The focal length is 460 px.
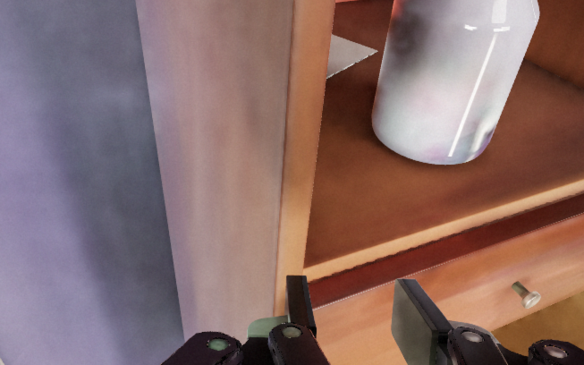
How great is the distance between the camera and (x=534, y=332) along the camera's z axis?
1.766 ft

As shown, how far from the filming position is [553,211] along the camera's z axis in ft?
1.026

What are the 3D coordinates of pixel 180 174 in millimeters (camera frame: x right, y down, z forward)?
(-114, -9, 463)

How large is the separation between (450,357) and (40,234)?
65.3cm

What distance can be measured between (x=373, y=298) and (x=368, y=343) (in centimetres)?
5.0

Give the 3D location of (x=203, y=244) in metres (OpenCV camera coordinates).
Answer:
(-0.083, 0.058, 0.427)

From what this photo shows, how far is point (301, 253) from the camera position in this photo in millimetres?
234

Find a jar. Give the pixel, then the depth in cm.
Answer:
(475,28), 26.0 cm

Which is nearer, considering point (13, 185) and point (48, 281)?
point (13, 185)

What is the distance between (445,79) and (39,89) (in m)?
0.454

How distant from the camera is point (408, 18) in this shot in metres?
0.280

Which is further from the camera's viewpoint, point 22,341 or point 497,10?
point 22,341

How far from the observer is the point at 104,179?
629mm

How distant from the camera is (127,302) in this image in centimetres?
80.0

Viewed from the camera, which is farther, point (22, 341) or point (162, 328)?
point (162, 328)

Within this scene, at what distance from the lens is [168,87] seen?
41.1 cm

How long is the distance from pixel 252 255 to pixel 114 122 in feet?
1.293

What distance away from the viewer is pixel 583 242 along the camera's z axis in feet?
1.136
